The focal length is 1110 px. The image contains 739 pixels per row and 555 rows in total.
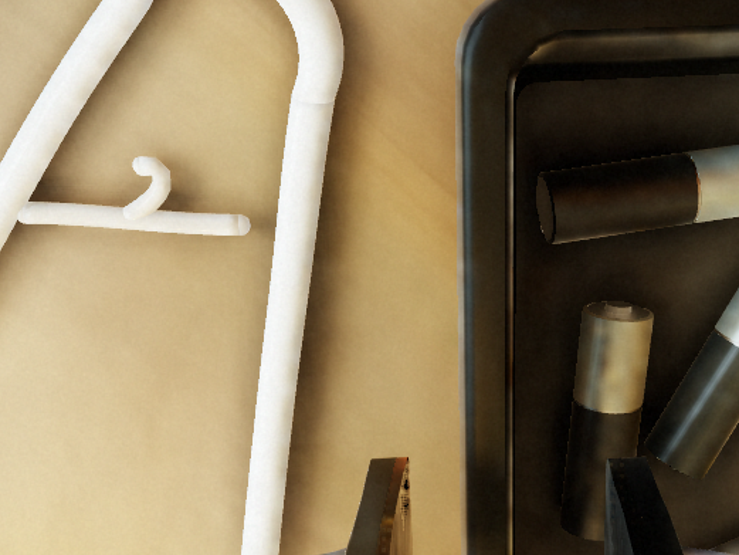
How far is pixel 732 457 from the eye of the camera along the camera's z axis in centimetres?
24.3

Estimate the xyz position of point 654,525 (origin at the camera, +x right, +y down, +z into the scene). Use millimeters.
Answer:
(41, 36, 158)

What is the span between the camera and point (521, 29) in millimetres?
166

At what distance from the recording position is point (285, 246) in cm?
21.9

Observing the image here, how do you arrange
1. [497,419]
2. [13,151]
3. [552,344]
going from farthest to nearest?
1. [552,344]
2. [13,151]
3. [497,419]

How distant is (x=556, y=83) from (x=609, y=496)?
3.26 inches

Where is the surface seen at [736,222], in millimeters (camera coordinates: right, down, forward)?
(77, -11, 226)

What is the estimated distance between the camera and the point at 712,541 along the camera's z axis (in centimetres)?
24.9

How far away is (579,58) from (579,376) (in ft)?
0.21

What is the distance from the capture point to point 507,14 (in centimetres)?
16.6

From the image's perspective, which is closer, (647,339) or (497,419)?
(497,419)

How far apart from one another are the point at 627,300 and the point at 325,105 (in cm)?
7.5

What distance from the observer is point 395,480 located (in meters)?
0.17

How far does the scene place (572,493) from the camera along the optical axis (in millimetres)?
232

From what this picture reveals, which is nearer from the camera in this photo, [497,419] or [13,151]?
[497,419]

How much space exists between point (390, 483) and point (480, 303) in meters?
0.03

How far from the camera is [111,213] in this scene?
217mm
